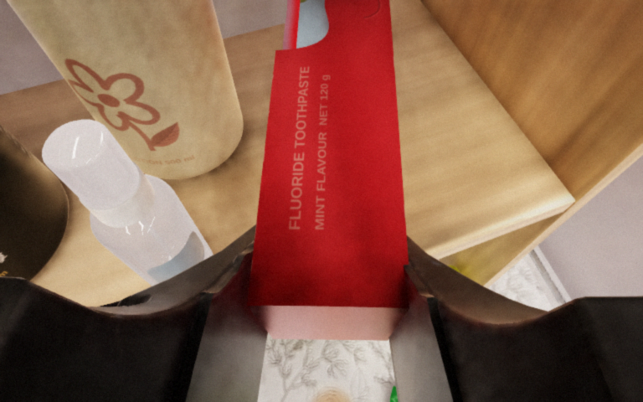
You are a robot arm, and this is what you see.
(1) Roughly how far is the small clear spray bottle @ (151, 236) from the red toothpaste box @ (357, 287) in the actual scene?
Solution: 3.3 in
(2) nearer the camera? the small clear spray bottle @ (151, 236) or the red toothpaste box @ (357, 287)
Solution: The red toothpaste box
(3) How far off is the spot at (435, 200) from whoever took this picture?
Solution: 9.0 in
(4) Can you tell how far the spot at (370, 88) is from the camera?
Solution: 5.1 in
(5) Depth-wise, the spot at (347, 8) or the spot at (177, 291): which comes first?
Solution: The spot at (177, 291)
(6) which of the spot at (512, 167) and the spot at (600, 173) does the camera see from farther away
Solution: The spot at (512, 167)
